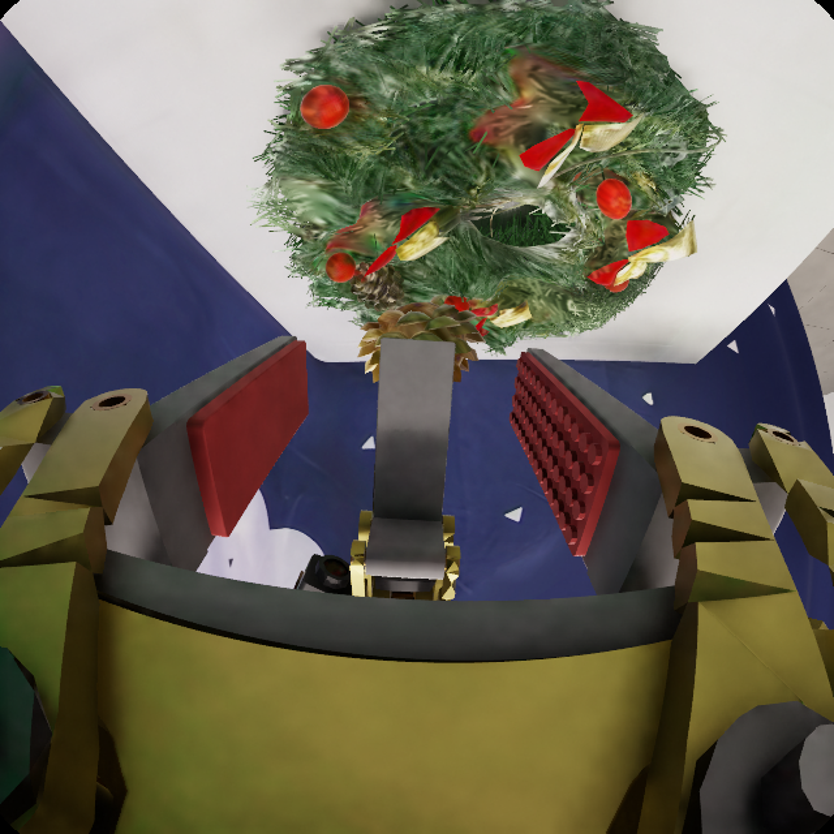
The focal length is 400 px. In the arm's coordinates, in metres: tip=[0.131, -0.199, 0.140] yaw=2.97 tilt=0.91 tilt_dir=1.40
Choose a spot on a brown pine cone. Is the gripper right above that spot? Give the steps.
Brown pine cone: pixel (448, 319)
Where the gripper would land: (429, 100)
Error right in the picture ≈ 0.012 m
Error up in the picture ≈ -0.010 m
Picture right, in the arm's axes = (cos(yaw), sin(yaw)) = (cos(2.97), sin(2.97)) = (-0.985, 0.171)
Picture up, in the arm's axes = (-sin(yaw), cos(yaw)) = (-0.171, -0.985)
Move = error right × picture right + error up × picture up = 0.012 × (-0.985, 0.171) + (-0.010) × (-0.171, -0.985) = (-0.010, 0.012) m
Goal = tip + move = (0.131, -0.199) + (-0.010, 0.012) = (0.121, -0.187) m
Distance to move = √((-0.010)² + 0.012²) = 0.016 m
Lined up (within 0.02 m)? 0.016 < 0.02, so yes
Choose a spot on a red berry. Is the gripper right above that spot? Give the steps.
Red berry: pixel (326, 102)
Where the gripper would land: (429, 100)
Error right in the picture ≈ -0.045 m
Error up in the picture ≈ 0.008 m
Picture right, in the arm's axes = (cos(yaw), sin(yaw)) = (cos(2.97), sin(2.97)) = (-0.985, 0.171)
Picture up, in the arm's axes = (-sin(yaw), cos(yaw)) = (-0.171, -0.985)
Move = error right × picture right + error up × picture up = -0.045 × (-0.985, 0.171) + 0.008 × (-0.171, -0.985) = (0.043, -0.016) m
Goal = tip + move = (0.131, -0.199) + (0.043, -0.016) = (0.174, -0.215) m
Distance to move = √(0.043² + (-0.016)²) = 0.046 m
Lined up (within 0.02 m)? 0.046 ≥ 0.02, so no
